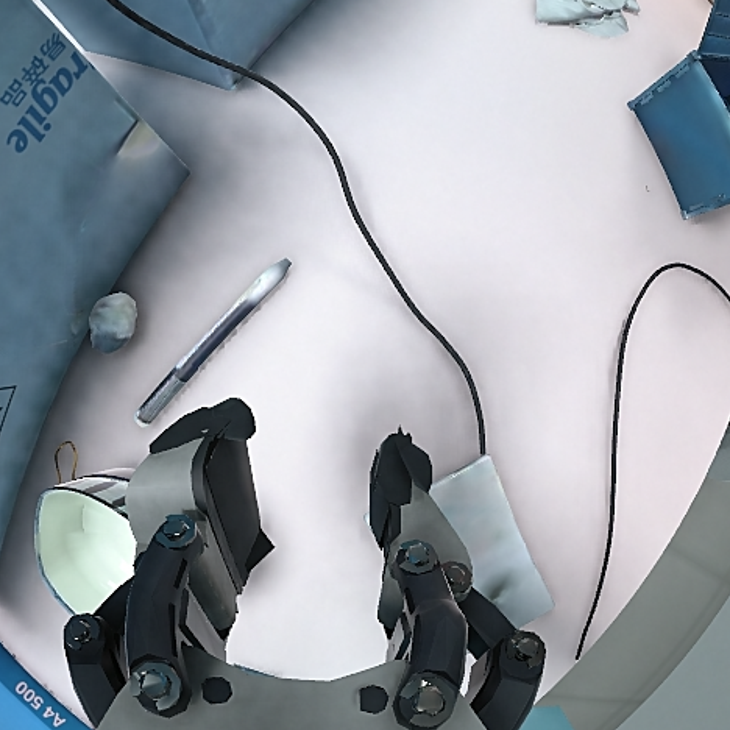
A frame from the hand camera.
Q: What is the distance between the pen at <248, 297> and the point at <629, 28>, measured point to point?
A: Close to 447 mm.
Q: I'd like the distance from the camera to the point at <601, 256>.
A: Approximately 239 mm.
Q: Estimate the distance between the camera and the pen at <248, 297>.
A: I'd say 219 mm.
